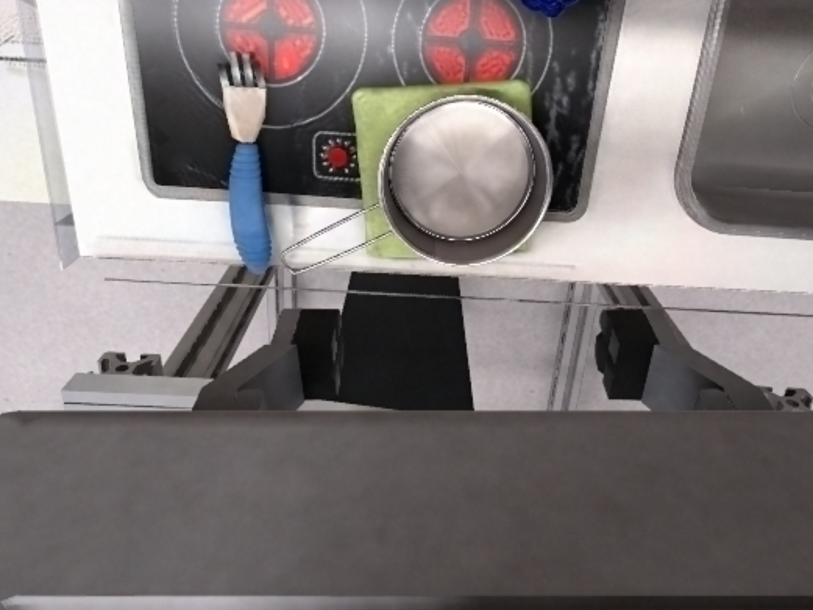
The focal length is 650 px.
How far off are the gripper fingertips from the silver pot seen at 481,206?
approx. 24.0 centimetres
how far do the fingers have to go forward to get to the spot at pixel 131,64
approx. 24.3 centimetres
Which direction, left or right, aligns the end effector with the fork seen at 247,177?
left
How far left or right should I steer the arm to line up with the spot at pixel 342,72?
left 6.1 centimetres
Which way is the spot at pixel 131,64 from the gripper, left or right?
left
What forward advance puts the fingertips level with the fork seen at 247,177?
approx. 22.3 centimetres
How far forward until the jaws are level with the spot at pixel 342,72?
approx. 24.4 centimetres
